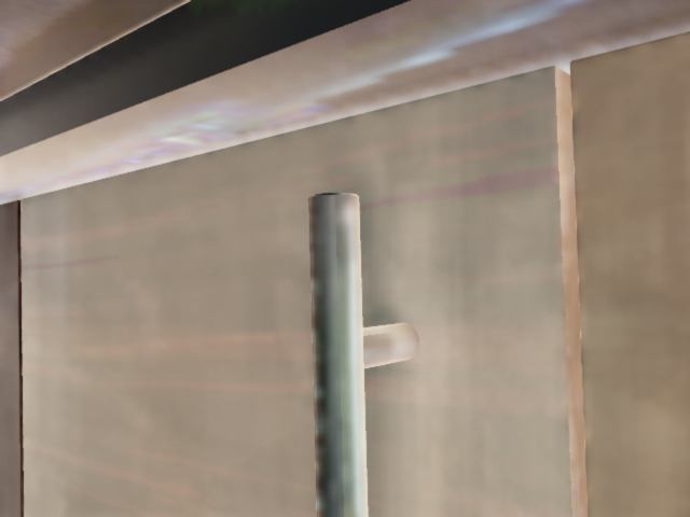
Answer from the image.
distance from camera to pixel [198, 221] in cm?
22.4 cm, roughly.
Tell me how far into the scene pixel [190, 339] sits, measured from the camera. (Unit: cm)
Estimated at 22.7 cm.
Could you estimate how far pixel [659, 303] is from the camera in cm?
Pixel [659, 303] sits about 12.3 cm away.
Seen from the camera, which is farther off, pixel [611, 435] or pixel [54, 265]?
That's pixel [54, 265].
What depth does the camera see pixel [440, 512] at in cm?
15.6 cm.
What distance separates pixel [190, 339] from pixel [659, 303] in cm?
Roughly 16.0 cm.
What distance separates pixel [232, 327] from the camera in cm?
It's about 21.1 cm away.
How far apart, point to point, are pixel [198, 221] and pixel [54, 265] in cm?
Best guess: 11.9 cm.
